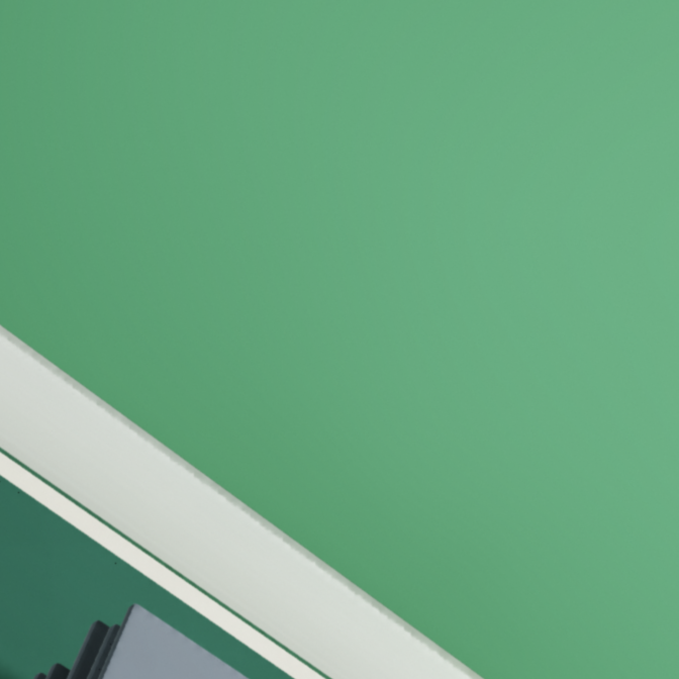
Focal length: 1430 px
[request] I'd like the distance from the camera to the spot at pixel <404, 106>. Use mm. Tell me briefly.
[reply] I'd say 471 millimetres.
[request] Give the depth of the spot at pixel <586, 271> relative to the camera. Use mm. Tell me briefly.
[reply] Estimated at 495 millimetres.
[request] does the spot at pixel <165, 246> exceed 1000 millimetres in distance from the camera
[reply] no
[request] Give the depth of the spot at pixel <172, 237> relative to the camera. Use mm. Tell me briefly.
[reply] It's about 531 millimetres away.
